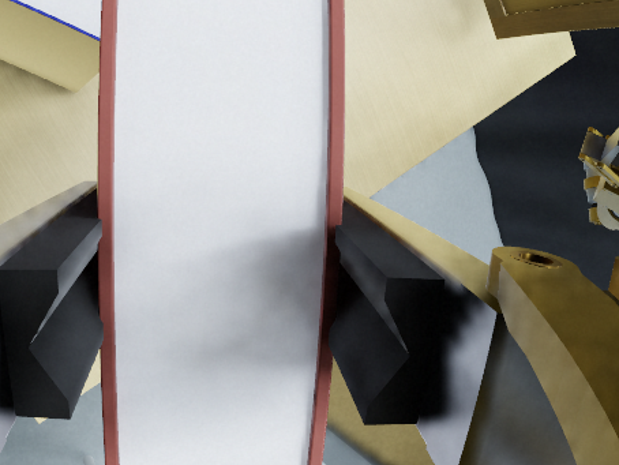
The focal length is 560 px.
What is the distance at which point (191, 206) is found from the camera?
8.9 centimetres

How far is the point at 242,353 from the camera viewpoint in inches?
3.64

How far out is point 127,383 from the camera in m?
0.089

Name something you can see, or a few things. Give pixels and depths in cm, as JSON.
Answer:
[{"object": "red book", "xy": [180, 201], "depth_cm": 8.9}]

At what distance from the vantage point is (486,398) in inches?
2.16

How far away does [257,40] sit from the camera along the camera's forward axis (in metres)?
0.089

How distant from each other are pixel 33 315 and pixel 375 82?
0.761 meters

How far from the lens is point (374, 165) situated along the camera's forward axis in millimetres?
790

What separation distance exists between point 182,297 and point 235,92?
3.5 centimetres

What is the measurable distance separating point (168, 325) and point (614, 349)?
0.236ft

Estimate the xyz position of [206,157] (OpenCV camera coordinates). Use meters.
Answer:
(-0.016, -0.012, 0.089)

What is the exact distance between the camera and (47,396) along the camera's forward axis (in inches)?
2.39

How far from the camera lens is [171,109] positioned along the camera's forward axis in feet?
0.286

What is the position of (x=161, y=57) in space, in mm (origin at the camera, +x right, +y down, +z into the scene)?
(-23, -29, 86)

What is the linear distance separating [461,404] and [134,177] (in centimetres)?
6.0
